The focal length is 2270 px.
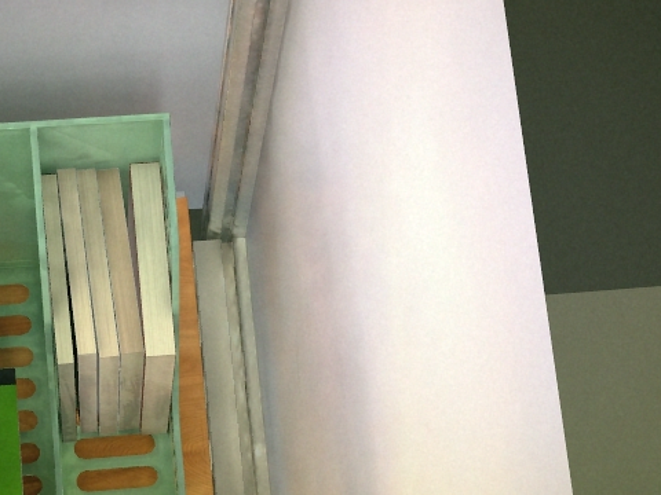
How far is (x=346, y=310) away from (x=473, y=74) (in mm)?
398

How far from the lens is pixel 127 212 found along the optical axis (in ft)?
5.107

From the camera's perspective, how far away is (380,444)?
3.556 ft

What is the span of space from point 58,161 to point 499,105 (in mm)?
738

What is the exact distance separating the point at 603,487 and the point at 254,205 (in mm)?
895

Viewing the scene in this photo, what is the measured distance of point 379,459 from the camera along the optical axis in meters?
1.092

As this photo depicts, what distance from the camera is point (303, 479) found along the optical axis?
4.736ft

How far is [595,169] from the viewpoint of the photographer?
2543mm

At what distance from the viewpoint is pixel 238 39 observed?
53.78 inches

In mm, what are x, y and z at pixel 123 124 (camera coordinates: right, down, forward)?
(-128, -76, 1402)

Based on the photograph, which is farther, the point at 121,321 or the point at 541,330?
the point at 121,321

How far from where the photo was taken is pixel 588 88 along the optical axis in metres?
2.575

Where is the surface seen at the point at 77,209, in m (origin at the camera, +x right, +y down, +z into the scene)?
(-0.162, -0.024, 1.451)

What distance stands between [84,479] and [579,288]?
3.298 ft

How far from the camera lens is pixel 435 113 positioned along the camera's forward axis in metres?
0.870

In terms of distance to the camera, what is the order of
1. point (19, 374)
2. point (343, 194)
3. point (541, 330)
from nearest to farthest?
1. point (541, 330)
2. point (343, 194)
3. point (19, 374)

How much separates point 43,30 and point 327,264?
27.8cm

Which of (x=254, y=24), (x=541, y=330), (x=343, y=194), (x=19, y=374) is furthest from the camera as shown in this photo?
(x=19, y=374)

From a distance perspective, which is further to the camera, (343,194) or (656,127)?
(656,127)

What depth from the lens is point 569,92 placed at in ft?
8.434

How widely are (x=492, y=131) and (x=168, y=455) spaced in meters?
0.884

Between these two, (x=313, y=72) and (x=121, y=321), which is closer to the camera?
(x=313, y=72)

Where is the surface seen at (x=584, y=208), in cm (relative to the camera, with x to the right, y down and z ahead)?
(28.3, -4.4, 252.7)
